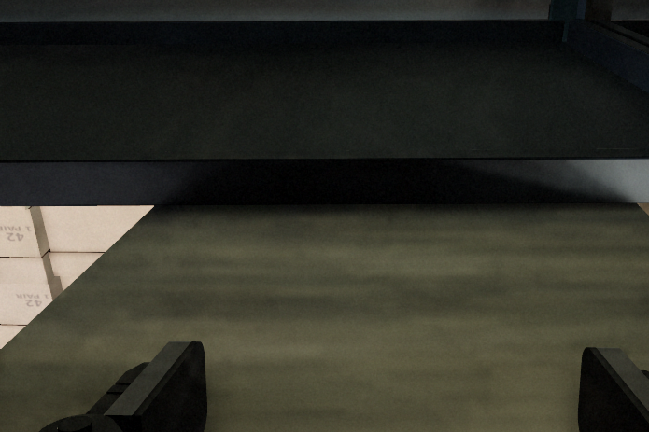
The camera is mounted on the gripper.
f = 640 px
Operator: Where does the surface at 259,181 sit laterally compared with the fingertips?
Robot: Left: 6.0 cm
Operator: Operator question: is the surface at 544,338 to the gripper's left in this view?
Robot: No
Operator: In the gripper's frame of reference, is the surface at 259,181 up or down from the jaws' axis, and how much?
Robot: Up: 2.6 cm
Operator: Does the TCP fall short of the surface at 259,181 after 34 cm along its heading?
Robot: No
Operator: On which side, left or right, of the fingers is the surface at 234,127?
Robot: Left
Operator: Please estimate how far the surface at 234,127 lies ahead of the gripper tips along its pointing axis.
Robot: 21.5 cm
Operator: How far must you still advance to be level with the surface at 544,338?
Robot: 3.9 cm
